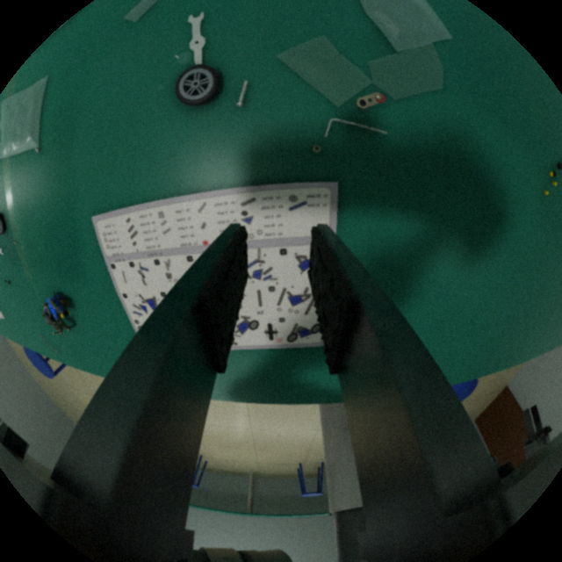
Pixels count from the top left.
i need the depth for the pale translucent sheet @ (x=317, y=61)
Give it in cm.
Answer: About 11.6 centimetres from the camera.
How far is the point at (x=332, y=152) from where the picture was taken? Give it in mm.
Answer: 155 millimetres or so.
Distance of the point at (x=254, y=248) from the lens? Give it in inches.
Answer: The point at (x=254, y=248) sits about 7.6 inches away.
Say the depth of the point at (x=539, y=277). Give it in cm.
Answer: 20.4 centimetres.
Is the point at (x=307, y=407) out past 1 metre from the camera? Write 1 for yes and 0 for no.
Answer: 1
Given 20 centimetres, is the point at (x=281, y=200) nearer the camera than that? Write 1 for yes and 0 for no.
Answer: 1
